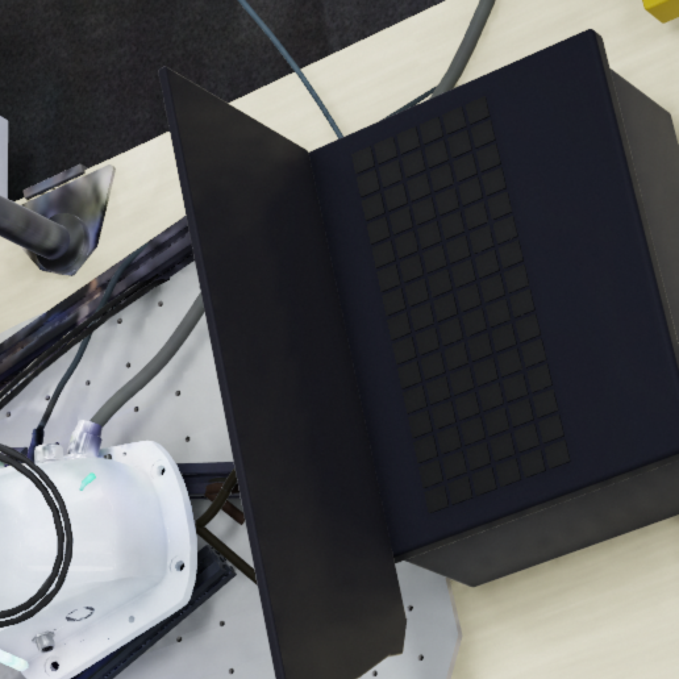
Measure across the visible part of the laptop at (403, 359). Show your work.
Actual size ≈ 31.6 cm
Edges: (221, 395), (669, 308)
Size in pixels = √((669 - 221)² + (395 - 308)²) = 456 px
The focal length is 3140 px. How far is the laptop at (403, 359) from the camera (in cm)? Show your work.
Distance = focal length · actual size / size in pixels = 3140 · 31.6 / 456 = 217.6 cm
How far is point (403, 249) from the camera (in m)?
2.25
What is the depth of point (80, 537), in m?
2.38
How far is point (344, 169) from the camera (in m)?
2.29
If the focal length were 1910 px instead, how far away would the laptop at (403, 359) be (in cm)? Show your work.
Distance = focal length · actual size / size in pixels = 1910 · 31.6 / 456 = 132.4 cm
